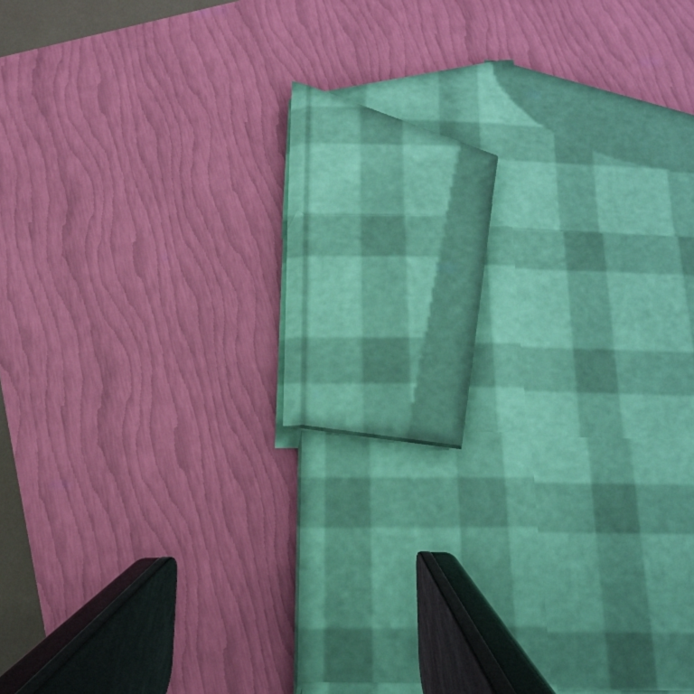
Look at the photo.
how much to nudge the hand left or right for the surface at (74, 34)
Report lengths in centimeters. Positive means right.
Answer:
-17.3
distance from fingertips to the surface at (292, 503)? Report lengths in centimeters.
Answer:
4.5
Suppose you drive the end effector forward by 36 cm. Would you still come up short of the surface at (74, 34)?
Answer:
no
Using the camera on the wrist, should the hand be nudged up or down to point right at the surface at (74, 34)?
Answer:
up
